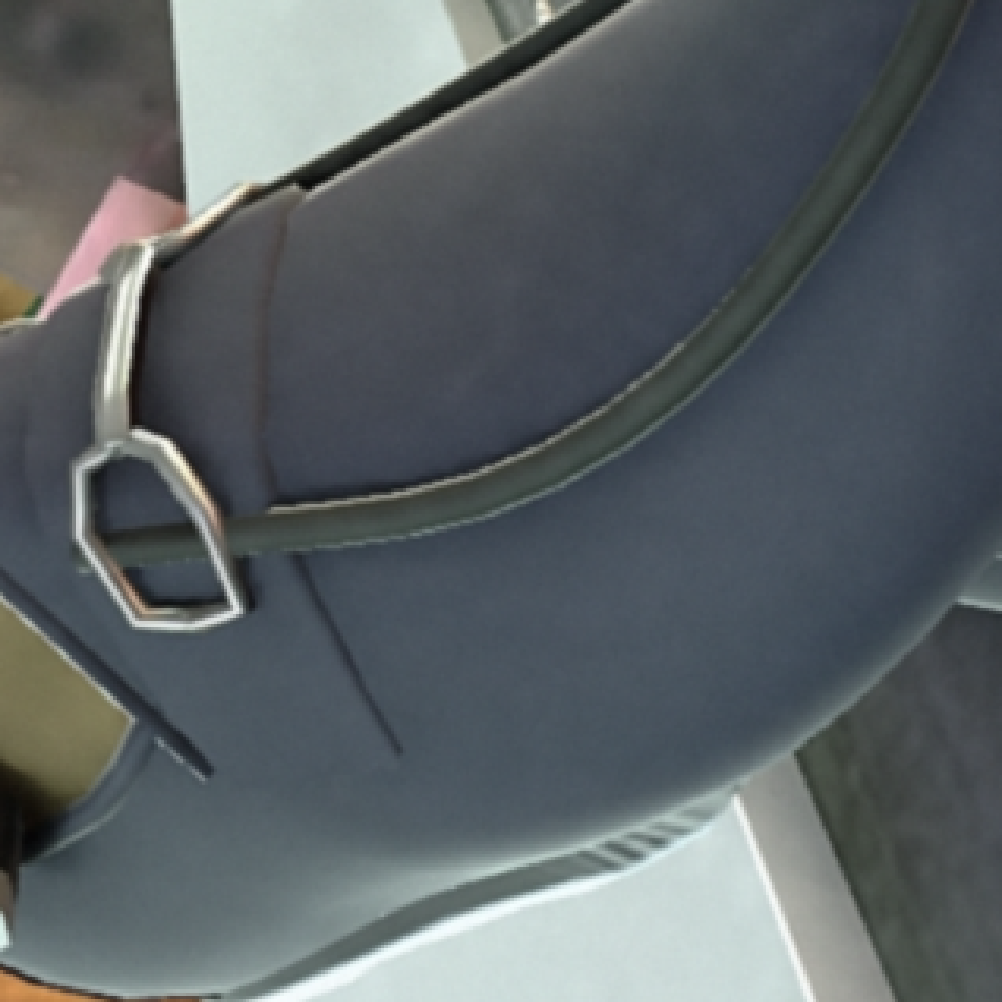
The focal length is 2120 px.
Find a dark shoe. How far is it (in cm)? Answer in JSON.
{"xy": [275, 515], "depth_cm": 20.8}
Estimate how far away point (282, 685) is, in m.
0.216
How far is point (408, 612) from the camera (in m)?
0.208
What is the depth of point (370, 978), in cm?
67.6
